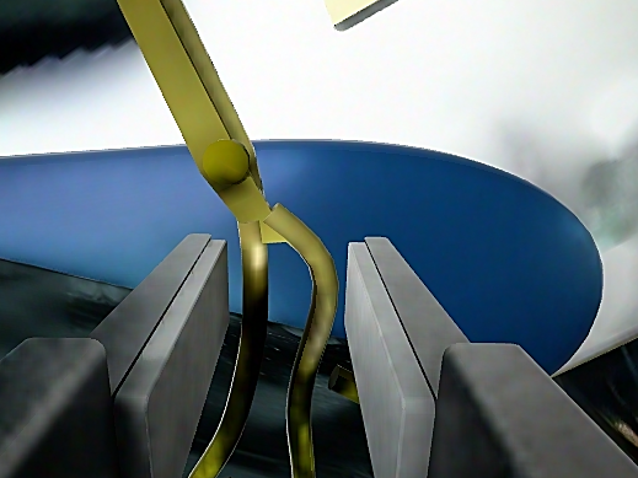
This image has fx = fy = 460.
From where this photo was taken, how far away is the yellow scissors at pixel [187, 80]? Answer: Approx. 77 mm.
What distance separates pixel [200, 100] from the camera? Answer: Approx. 78 mm.
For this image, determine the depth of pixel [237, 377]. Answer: Approx. 95 mm.
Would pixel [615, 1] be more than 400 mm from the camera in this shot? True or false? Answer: False.
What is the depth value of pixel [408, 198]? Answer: Approx. 203 mm.
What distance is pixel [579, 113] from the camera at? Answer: Approx. 318 mm.
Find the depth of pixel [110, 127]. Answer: Approx. 308 mm.
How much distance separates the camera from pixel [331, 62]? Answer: Approx. 301 mm.
